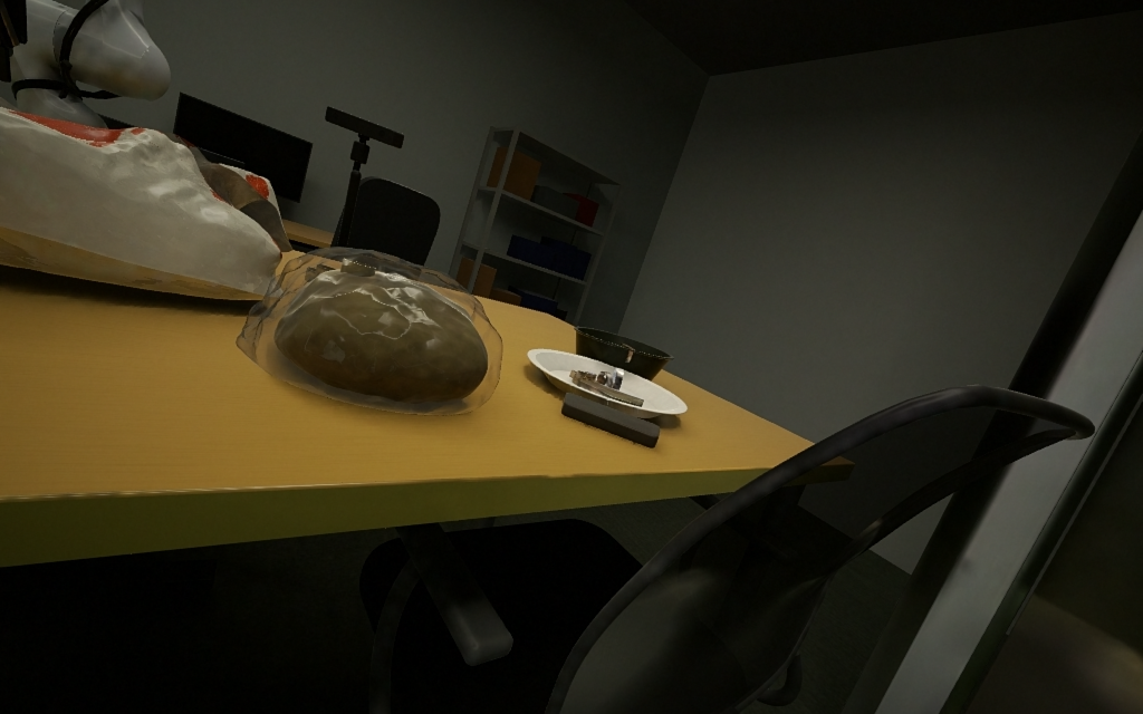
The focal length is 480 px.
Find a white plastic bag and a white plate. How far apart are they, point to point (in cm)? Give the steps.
White plastic bag: at (157, 224), depth ≈ 39.6 cm
White plate: at (632, 398), depth ≈ 61.3 cm
Offset across the image ≈ 45.2 cm
Depth offset = 61.3 − 39.6 = 21.7 cm
Straight-line distance = √(offset across the image² + depth offset²) = √(45.2² + 21.7²) = 50.1 cm
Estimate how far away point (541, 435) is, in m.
0.43
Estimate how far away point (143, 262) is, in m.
0.39
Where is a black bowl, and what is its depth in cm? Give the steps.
Location: (650, 366)
Edges: (576, 336), (662, 367)
Size in pixels = √((662 − 576)² + (367 − 336)²) = 91 px
True size ≈ 15.4 cm
Depth = focal length × true size ÷ size in pixels = 480 × 15.4 ÷ 91 = 81.2 cm
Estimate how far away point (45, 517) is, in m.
0.19
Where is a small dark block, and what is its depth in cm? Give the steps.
Location: (595, 417)
Edges: (562, 402), (658, 438)
Size in pixels = √((658 − 562)² + (438 − 402)²) = 103 px
True size ≈ 10.6 cm
Depth = focal length × true size ÷ size in pixels = 480 × 10.6 ÷ 103 = 49.4 cm
